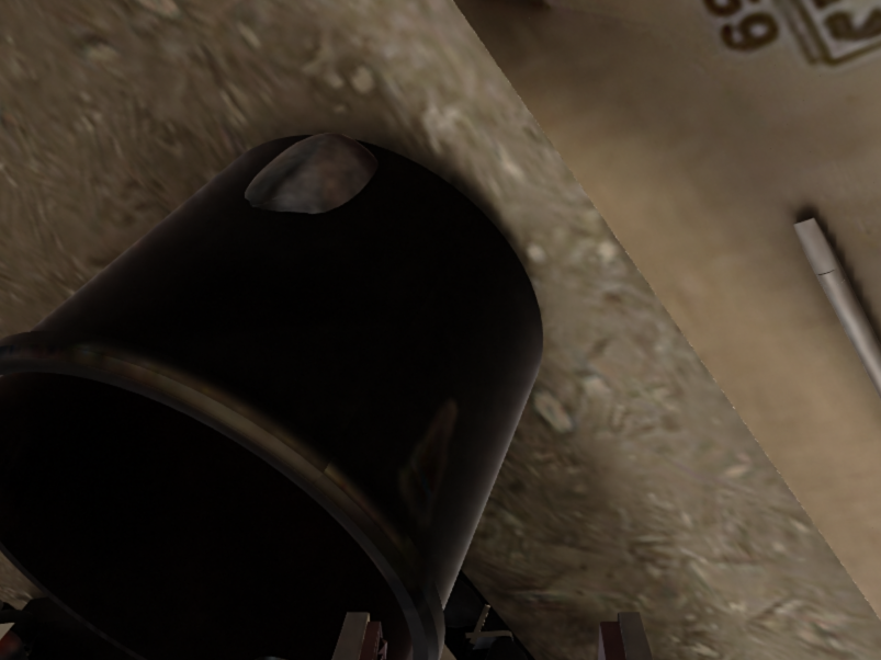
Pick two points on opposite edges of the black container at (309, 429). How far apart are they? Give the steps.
Actual size ≈ 11.1 cm
Opposite edges: (28, 330), (492, 488)
Apparent size = √((492 − 28)² + (488 − 330)²) = 490 px
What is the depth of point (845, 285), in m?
0.23
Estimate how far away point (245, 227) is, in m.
0.22
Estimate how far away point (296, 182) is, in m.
0.22
